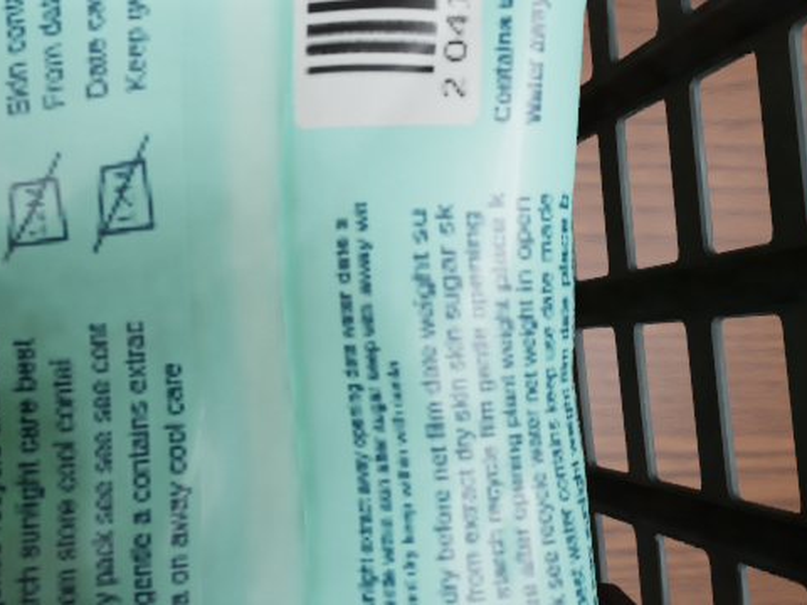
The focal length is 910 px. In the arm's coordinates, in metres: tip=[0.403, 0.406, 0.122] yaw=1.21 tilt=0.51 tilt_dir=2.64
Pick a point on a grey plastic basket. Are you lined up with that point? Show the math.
Grey plastic basket: pixel (797, 286)
Spot straight below the gripper: (240, 478)
Offset right in the image ≈ 0.070 m
Offset up in the image ≈ 0.039 m
Image right, in the arm's axes = (cos(yaw), sin(yaw)) = (cos(1.21), sin(1.21)) = (0.353, 0.936)
Image up, in the arm's axes = (-sin(yaw), cos(yaw)) = (-0.936, 0.353)
Move = offset right × image right + offset up × image up = 0.070 × (0.353, 0.936) + 0.039 × (-0.936, 0.353) = (-0.012, 0.079) m
Target = tip + move = (0.403, 0.406) + (-0.012, 0.079) = (0.391, 0.485) m
Distance to move = √((-0.012)² + 0.079²) = 0.080 m
Lined up (within 0.02 m)? 0.080 ≥ 0.02, so no
